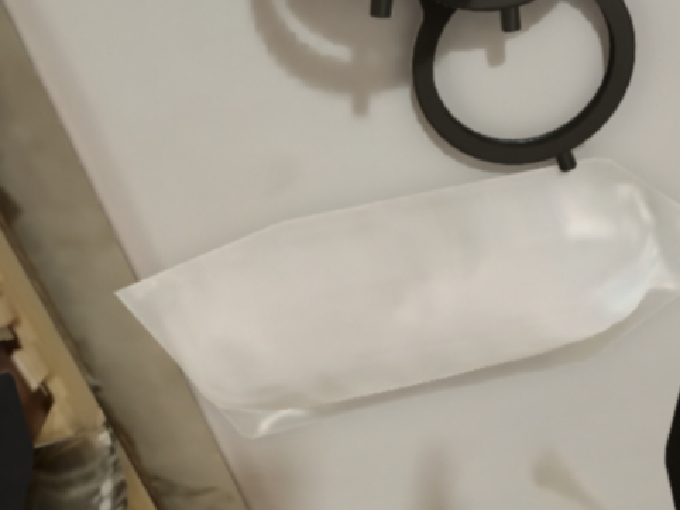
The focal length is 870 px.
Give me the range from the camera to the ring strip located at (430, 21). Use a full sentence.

The estimated depth of the ring strip located at (430, 21) from the camera is 20.8cm.

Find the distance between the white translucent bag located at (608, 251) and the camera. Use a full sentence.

The camera depth at the white translucent bag located at (608, 251) is 23.0cm.

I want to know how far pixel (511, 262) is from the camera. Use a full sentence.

From the lens, pixel (511, 262) is about 23.2cm away.

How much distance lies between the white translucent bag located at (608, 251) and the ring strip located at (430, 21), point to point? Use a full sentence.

The distance separating the white translucent bag located at (608, 251) and the ring strip located at (430, 21) is roughly 7.7cm.

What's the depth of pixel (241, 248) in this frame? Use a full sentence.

The distance between the lens and pixel (241, 248) is 24.9cm.

